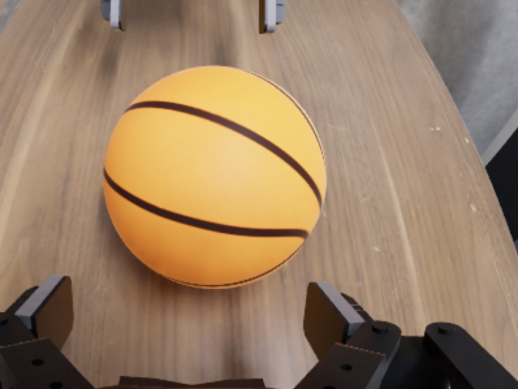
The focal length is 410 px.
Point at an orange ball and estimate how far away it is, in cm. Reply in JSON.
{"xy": [221, 214], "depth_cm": 15.8}
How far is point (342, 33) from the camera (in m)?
0.415
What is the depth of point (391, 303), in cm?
22.9
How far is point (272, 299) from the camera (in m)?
0.231
